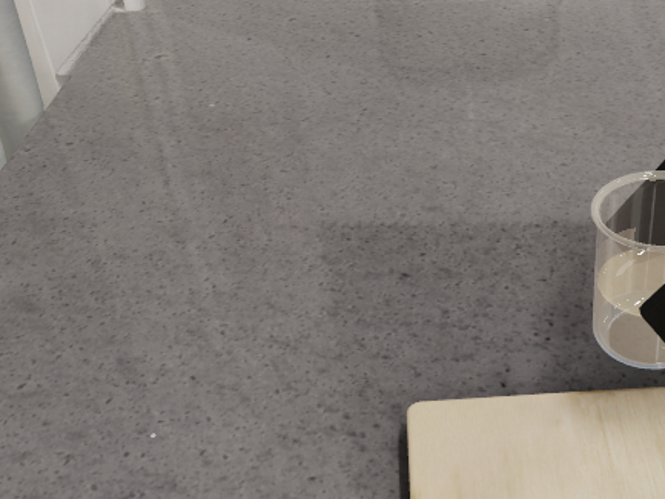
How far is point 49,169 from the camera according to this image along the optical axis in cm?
66.0

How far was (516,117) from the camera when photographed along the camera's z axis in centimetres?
64.8

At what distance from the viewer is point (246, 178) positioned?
2.051 feet

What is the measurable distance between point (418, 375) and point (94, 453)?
0.148 meters

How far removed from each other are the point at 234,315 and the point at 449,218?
0.435ft

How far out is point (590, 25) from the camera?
742mm

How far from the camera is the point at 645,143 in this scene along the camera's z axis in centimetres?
60.7

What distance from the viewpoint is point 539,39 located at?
73.3 centimetres

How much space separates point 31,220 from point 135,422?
7.68 inches

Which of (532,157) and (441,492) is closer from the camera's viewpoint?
(441,492)

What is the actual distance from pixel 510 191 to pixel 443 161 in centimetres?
5.2

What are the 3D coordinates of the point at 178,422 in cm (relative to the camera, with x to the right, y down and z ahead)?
(-6.9, 7.8, 46.3)

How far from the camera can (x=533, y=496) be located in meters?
0.379

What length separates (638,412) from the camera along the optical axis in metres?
0.407

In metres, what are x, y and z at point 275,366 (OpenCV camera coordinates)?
(-0.027, 0.055, 0.486)

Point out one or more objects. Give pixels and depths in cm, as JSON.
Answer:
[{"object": "clear beaker", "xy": [636, 228], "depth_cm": 38.5}]

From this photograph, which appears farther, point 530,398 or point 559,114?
point 559,114
